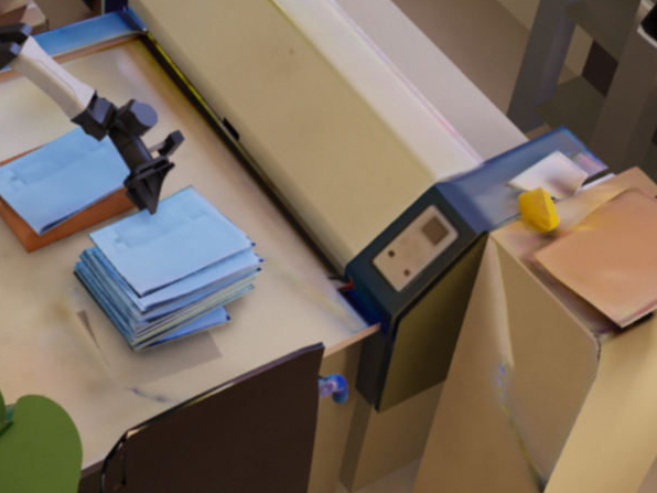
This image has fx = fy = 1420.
Comparing pixel column 208, row 57 and the dark brown panel at pixel column 238, row 439, the more distant object is pixel column 208, row 57.
The depth of the brown cardboard file box at pixel column 32, row 245 is 3.04 m.
Seen from the camera, the light blue folder at pixel column 190, row 227 lies at a depth of 3.00 m.
From the brown cardboard file box at pixel column 32, row 245 to the light blue folder at pixel column 190, row 227 it is 0.35 m.
Seen from the camera, pixel column 35, row 403 lies at a depth of 2.15 m.
The real-world distance between pixel column 277, row 184 and the dark brown panel at pixel column 238, row 439 is approximately 0.70 m.
The distance from the camera to pixel column 379, row 394 is 3.20 m.
